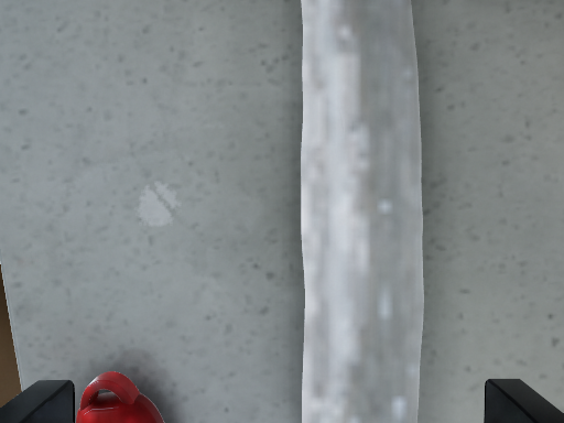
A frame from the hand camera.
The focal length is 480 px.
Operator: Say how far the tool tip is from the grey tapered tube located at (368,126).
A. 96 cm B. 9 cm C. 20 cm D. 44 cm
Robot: B
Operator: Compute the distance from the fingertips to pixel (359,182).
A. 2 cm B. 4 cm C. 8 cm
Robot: C
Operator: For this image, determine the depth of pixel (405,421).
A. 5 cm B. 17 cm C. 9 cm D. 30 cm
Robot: B
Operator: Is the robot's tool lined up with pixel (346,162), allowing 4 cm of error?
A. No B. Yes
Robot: A
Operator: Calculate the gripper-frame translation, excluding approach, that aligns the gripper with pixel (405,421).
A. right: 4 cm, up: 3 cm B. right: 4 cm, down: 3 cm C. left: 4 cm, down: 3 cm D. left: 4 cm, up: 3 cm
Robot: B
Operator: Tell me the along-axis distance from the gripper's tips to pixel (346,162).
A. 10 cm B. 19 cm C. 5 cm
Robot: C
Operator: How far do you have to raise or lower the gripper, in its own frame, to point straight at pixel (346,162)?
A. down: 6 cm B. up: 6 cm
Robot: B
